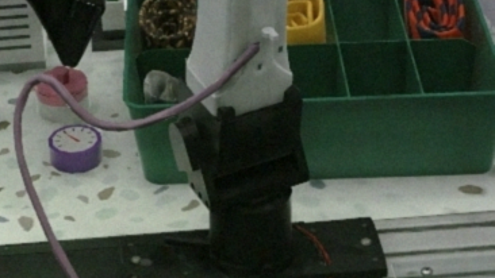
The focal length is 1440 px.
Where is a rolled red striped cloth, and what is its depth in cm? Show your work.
Pixel: (441, 6)
Edge pixels: (404, 4), (462, 3)
Size in the image = √((462 - 404)² + (4 - 3)²) = 58 px
Actual size ≈ 5.0 cm
Distance from the camera = focal length · actual size / size in the image = 1440 · 5.0 / 58 = 124.1 cm
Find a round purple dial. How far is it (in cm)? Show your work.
Pixel: (84, 145)
Edge pixels: (48, 152), (102, 146)
Size in the image = √((102 - 48)² + (152 - 146)²) = 54 px
Actual size ≈ 4.6 cm
Distance from the camera = focal length · actual size / size in the image = 1440 · 4.6 / 54 = 122.7 cm
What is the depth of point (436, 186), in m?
1.176
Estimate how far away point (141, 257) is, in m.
1.110
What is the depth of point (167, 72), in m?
1.272
